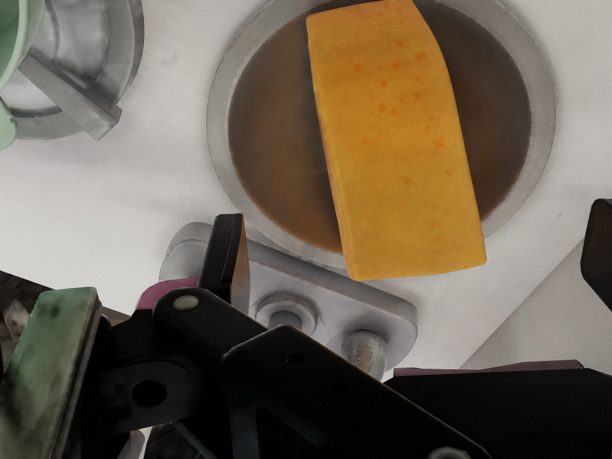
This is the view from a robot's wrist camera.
Prompt: Which of the yellow sponge located at [379, 106] and point [288, 48] has the smaller distance to the fingertips?
Response: The yellow sponge located at [379, 106]

Prompt: In end-effector terms, how much left/right and up/down until the tool tip points at point [276, 37]?
Response: 3.7 cm to the left; 1.9 cm up

Prompt: Compute the distance between the fingertips and point [370, 90].
Response: 8.7 cm

Prompt: how far till the fingertips are even with point [276, 37]
Response: 16.3 cm

